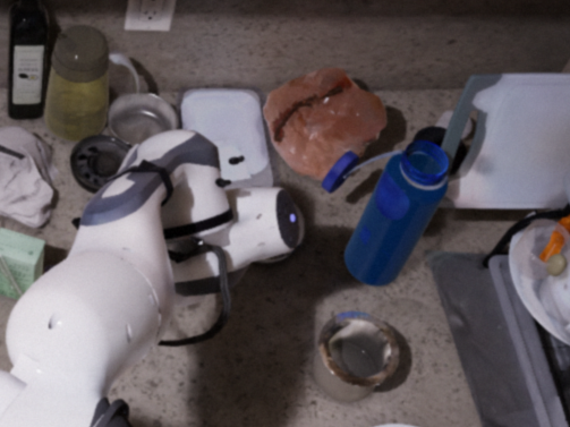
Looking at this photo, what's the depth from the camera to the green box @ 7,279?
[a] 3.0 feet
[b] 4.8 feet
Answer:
[b]
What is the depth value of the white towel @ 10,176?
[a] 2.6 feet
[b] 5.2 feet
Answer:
[b]
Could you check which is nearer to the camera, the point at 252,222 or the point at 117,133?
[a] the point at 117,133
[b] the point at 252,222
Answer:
[b]
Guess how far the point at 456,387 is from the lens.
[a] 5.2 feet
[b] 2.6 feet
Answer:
[a]
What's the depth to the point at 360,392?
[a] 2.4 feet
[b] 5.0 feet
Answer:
[b]
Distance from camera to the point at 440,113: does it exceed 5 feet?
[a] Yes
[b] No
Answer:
[a]
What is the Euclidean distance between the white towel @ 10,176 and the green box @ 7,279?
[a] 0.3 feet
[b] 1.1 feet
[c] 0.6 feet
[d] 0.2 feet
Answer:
[c]
